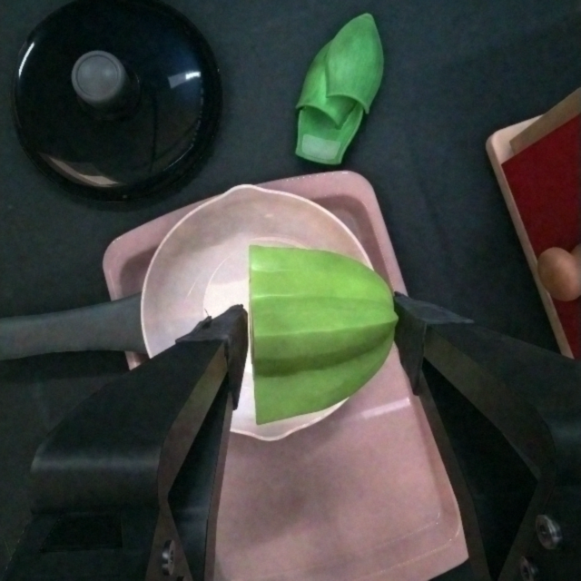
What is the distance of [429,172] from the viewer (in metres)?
0.26

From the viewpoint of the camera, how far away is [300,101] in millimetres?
256

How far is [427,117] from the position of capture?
26.1cm

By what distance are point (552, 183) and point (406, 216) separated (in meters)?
0.07

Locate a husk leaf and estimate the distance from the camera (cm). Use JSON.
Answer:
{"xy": [335, 107], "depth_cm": 25.0}

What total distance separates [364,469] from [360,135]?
0.18 meters

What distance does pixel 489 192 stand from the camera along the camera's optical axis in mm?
260

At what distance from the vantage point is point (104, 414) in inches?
3.19

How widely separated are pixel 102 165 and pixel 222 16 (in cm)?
10.6

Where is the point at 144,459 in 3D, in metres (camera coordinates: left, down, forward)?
(0.022, 0.025, 0.071)

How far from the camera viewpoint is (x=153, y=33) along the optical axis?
24.8 centimetres

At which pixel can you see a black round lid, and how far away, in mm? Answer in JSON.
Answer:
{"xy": [151, 92], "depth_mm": 247}

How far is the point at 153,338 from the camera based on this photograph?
236mm

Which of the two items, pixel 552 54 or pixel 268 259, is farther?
pixel 552 54

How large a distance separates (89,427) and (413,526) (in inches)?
9.01

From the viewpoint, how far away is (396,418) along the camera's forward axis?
0.26m

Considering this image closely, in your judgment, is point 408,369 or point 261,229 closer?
point 408,369

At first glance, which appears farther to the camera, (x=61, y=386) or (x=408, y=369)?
(x=61, y=386)

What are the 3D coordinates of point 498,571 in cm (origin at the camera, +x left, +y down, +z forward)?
(-4.3, 5.7, 9.7)
